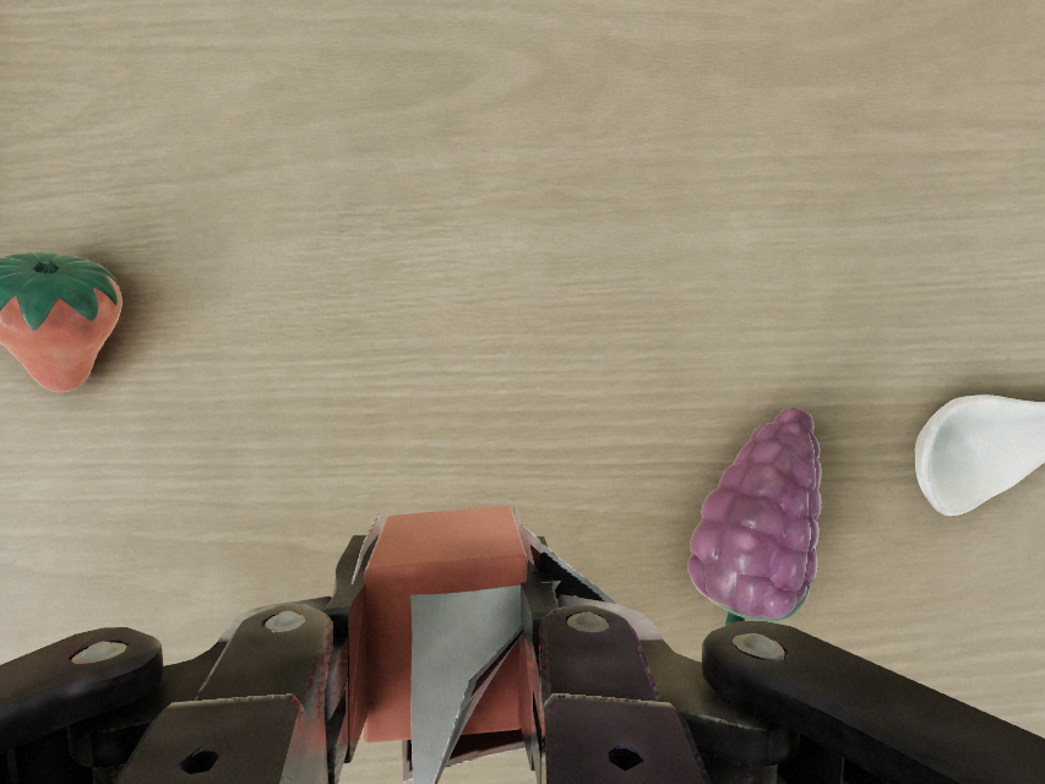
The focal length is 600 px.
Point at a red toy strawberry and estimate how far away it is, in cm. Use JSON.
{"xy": [47, 299], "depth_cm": 19.7}
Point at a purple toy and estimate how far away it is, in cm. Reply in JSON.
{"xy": [750, 581], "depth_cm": 19.9}
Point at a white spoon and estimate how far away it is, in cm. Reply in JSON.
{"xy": [954, 455], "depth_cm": 23.9}
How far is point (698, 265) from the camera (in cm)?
23.7
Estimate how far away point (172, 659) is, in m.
0.248
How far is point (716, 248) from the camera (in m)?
0.236
